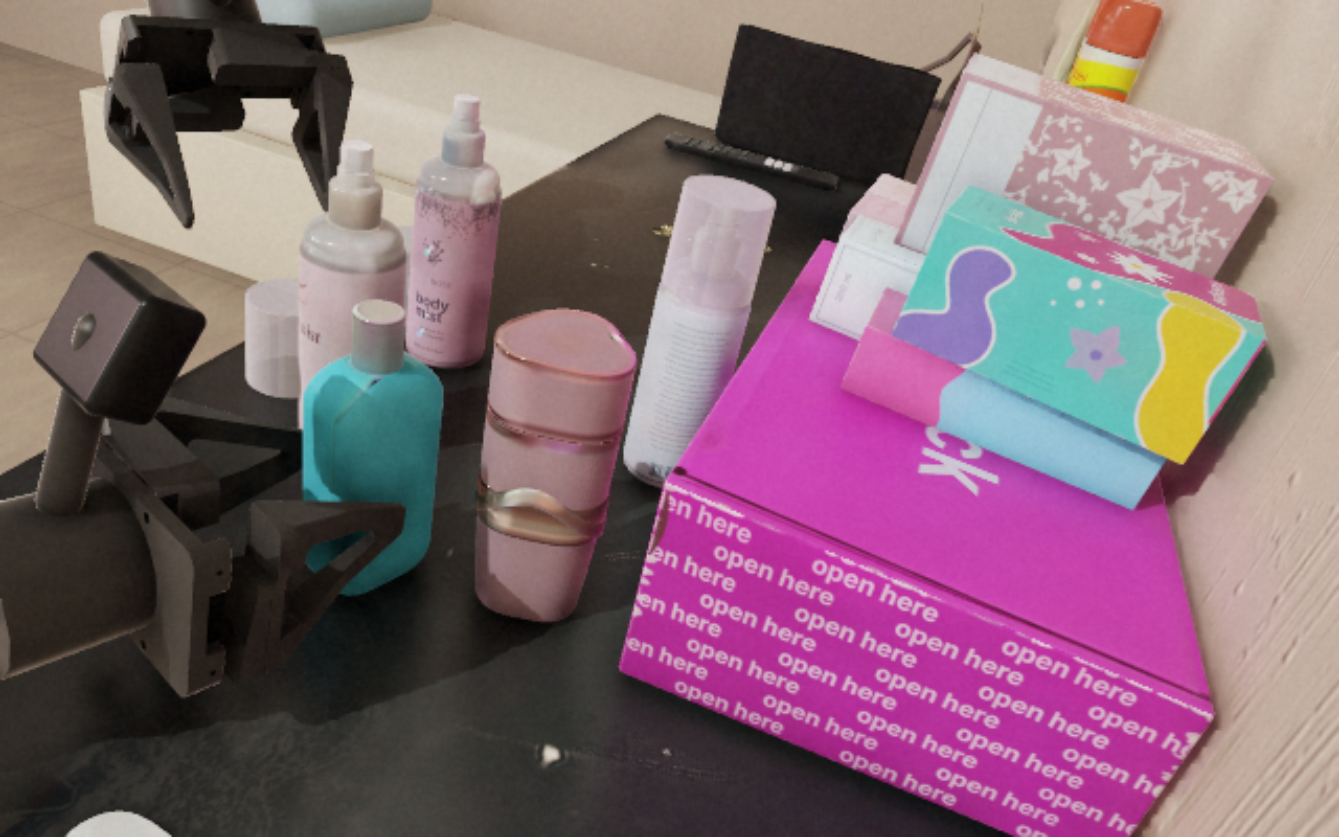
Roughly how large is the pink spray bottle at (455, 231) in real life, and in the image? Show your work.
Real size ≈ 17.1 cm
Opposite edges: (446, 367), (465, 94)
Apparent size = √((465 − 446)² + (367 − 94)²) = 274 px
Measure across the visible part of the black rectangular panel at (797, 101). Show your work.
Real size ≈ 25.1 cm
Opposite edges: (726, 82), (920, 134)
Apparent size = √((920 − 726)² + (134 − 82)²) = 201 px
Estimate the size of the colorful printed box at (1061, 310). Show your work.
Real size ≈ 13.9 cm
Opposite edges: (927, 251), (1234, 387)
Apparent size = √((1234 − 927)² + (387 − 251)²) = 336 px
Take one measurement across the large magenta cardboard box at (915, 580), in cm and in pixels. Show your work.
Real size ≈ 22.2 cm
Opposite edges: (694, 436), (1185, 757)
Apparent size = √((1185 − 694)² + (757 − 436)²) = 587 px
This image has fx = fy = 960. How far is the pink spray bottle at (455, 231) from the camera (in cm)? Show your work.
Depth = focal length × real size ÷ apparent size = 960 × 17.1 ÷ 274 = 59.9 cm
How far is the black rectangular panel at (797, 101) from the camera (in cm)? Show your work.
Depth = focal length × real size ÷ apparent size = 960 × 25.1 ÷ 201 = 119.9 cm
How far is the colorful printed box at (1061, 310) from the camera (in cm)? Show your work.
Depth = focal length × real size ÷ apparent size = 960 × 13.9 ÷ 336 = 39.7 cm
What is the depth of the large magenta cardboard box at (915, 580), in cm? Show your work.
Depth = focal length × real size ÷ apparent size = 960 × 22.2 ÷ 587 = 36.3 cm
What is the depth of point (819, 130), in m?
1.200
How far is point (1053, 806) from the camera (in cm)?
38.4
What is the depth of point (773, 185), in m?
1.130
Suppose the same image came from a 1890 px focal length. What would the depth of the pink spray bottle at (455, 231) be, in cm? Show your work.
Depth = focal length × real size ÷ apparent size = 1890 × 17.1 ÷ 274 = 118.0 cm
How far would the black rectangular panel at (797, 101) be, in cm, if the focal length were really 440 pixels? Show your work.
Depth = focal length × real size ÷ apparent size = 440 × 25.1 ÷ 201 = 54.9 cm
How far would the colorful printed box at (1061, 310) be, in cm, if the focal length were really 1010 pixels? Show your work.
Depth = focal length × real size ÷ apparent size = 1010 × 13.9 ÷ 336 = 41.8 cm
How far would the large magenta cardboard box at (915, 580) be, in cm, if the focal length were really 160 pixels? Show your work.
Depth = focal length × real size ÷ apparent size = 160 × 22.2 ÷ 587 = 6.1 cm
